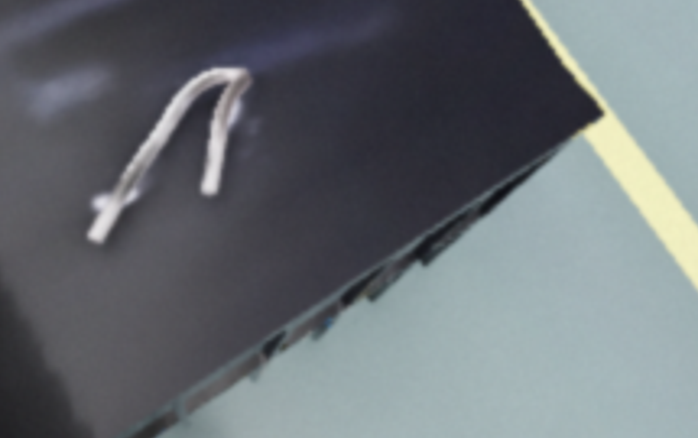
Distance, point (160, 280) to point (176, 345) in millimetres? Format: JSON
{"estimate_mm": 34}
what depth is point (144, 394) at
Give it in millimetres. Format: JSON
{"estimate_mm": 421}
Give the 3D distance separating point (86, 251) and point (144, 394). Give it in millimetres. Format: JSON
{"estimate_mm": 79}
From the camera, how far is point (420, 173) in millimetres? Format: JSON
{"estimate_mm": 473}
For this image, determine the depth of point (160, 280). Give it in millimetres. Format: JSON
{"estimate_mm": 436}
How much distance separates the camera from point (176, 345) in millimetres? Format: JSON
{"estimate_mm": 428}
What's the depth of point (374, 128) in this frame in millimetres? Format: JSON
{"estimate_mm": 476}
